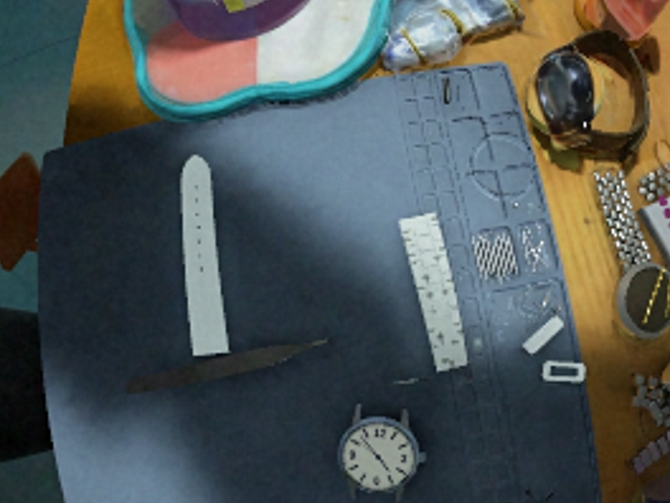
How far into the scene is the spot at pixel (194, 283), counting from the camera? 0.221m
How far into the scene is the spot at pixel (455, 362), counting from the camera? 0.200m
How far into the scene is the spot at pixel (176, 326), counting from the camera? 0.223m
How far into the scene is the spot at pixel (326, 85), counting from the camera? 0.225m
